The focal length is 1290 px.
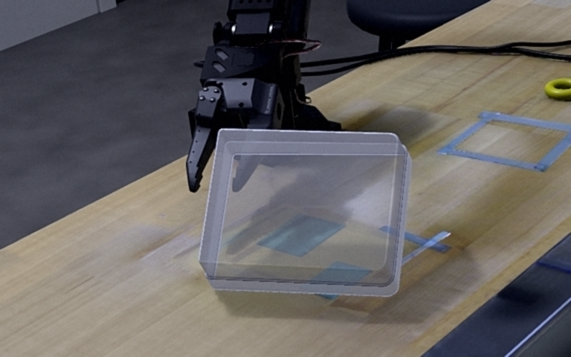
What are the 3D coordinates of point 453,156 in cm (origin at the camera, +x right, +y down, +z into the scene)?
(15.5, -2.0, 119.5)

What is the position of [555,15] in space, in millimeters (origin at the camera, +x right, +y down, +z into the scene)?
(316, -190, 1512)

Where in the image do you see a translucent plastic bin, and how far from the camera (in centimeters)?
[305,209], 96.8 centimeters

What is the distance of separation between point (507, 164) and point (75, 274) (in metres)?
0.397

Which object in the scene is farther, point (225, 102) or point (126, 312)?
point (225, 102)

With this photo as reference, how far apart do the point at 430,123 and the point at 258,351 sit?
1.354ft

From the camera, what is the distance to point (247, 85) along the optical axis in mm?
1080

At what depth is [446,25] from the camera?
1525 millimetres

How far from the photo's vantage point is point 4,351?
3.194ft

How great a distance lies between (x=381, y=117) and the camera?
1297 mm

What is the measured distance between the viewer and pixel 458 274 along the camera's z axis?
1.002 m

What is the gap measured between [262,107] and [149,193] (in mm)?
179

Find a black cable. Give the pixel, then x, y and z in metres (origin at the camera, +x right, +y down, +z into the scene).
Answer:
(444, 48), at (0.177, -0.145, 1.440)

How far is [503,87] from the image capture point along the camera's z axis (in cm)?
133.3

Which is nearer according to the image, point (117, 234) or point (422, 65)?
point (117, 234)

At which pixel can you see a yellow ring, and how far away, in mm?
[549,89], 1289 mm

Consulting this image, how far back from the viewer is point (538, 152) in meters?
1.183

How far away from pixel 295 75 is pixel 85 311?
310mm

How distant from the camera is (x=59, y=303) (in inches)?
40.54

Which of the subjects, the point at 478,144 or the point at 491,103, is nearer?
the point at 478,144
